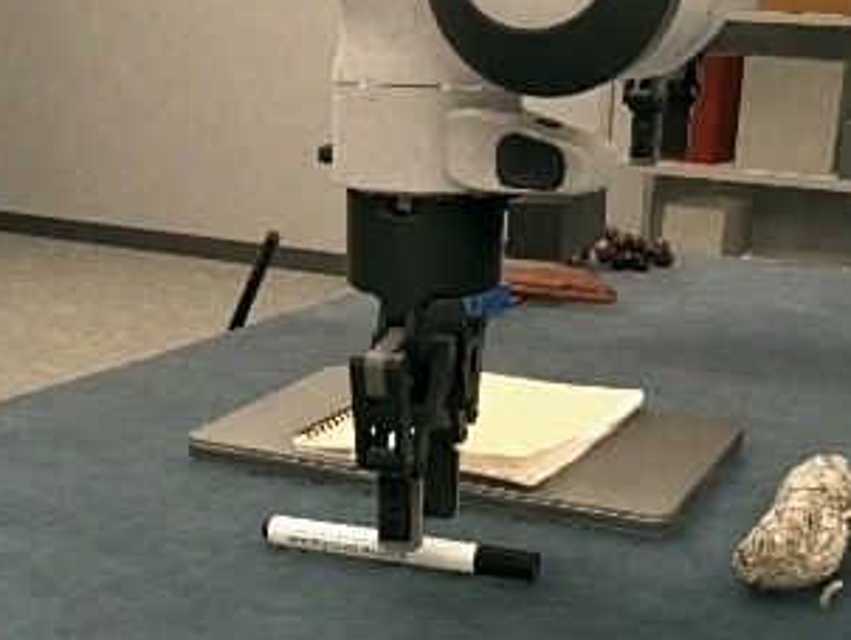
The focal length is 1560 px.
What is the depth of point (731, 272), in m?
1.661
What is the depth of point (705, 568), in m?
0.811
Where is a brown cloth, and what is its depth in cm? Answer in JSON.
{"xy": [545, 280], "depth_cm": 146.3}
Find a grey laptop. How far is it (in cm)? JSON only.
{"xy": [657, 483], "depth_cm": 89.3}
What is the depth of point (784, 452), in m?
1.020
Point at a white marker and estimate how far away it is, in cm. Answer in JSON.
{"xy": [302, 534], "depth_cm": 80.5}
